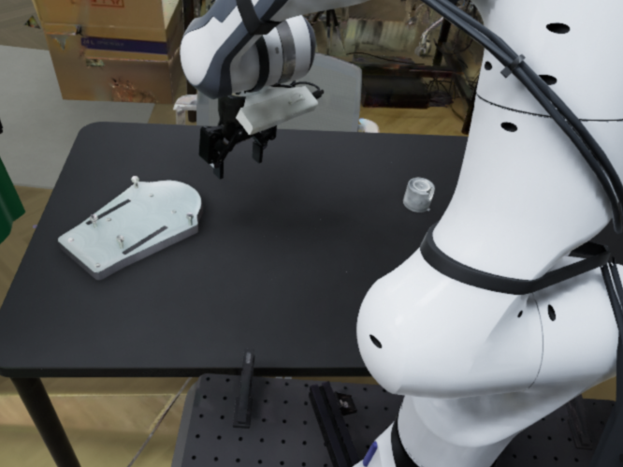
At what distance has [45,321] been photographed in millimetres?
900

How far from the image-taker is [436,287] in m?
0.409

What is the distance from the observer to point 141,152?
1.249 metres

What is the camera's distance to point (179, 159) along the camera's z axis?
124.1 cm

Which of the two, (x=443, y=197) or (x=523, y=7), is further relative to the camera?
(x=443, y=197)

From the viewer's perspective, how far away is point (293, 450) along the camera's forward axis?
2.513 feet

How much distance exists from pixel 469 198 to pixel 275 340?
0.583 m

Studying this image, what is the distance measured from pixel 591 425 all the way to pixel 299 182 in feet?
2.357

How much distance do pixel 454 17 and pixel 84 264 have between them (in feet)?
2.703

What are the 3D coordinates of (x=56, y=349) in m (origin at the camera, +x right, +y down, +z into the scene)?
(-0.404, 0.184, 0.865)

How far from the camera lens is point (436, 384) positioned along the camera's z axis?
419 millimetres

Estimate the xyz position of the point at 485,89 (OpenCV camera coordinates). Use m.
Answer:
(0.119, -0.098, 0.371)

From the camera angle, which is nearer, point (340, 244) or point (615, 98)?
point (615, 98)

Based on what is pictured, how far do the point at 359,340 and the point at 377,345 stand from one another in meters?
0.027

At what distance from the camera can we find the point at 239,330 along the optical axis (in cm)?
92.3

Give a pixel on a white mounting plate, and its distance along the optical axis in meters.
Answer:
[125,235], 1.026 meters

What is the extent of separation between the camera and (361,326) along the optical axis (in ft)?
1.462
